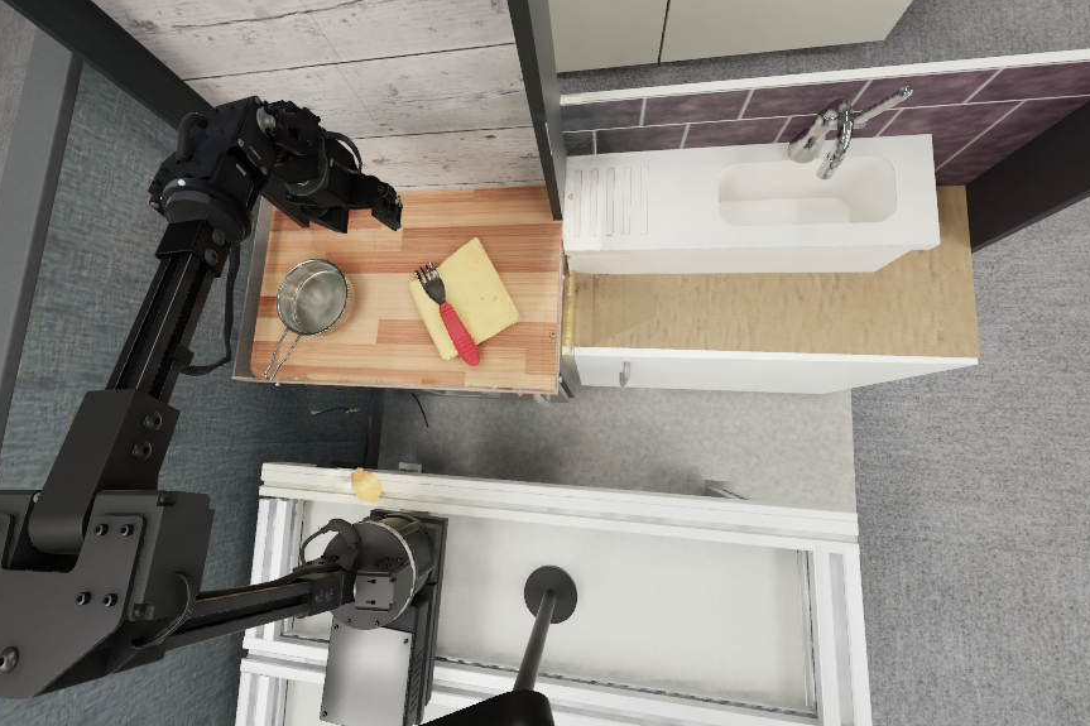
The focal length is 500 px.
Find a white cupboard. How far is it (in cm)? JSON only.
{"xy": [766, 375], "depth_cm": 76.6}
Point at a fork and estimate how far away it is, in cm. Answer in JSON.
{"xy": [470, 349], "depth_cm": 57.3}
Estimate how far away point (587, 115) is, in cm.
52.5
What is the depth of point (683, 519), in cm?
51.5
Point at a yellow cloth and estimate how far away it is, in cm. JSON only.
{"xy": [474, 272], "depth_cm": 59.9}
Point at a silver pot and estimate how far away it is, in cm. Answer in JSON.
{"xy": [301, 303], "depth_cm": 65.3}
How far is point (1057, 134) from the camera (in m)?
0.485
